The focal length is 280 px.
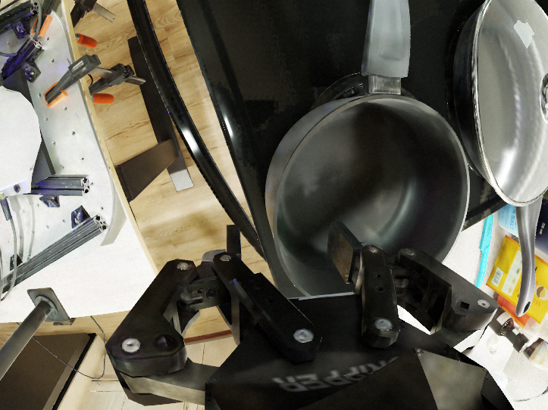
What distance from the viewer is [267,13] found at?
0.233 meters

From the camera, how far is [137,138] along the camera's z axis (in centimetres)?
107.8

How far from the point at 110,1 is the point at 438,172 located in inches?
53.37

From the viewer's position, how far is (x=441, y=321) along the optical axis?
3.62 inches

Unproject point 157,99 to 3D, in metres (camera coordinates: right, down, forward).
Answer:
(-0.438, -0.404, 0.953)

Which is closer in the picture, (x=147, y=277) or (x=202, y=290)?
(x=202, y=290)

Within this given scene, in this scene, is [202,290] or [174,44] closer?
[202,290]

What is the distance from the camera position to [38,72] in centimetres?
27.3

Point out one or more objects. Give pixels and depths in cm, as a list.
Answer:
- glass lid (516, 72): 19.1 cm

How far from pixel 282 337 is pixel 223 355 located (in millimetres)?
1412

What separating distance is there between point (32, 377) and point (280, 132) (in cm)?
180.0

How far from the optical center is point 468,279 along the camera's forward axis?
46.2 cm

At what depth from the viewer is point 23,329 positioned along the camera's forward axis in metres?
0.314

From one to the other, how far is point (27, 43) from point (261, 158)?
1.237 feet

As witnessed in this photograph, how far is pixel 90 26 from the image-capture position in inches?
34.25

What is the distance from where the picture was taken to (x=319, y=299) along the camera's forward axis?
0.100 metres

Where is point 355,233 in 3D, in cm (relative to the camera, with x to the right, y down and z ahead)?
(9.2, 3.2, 31.0)
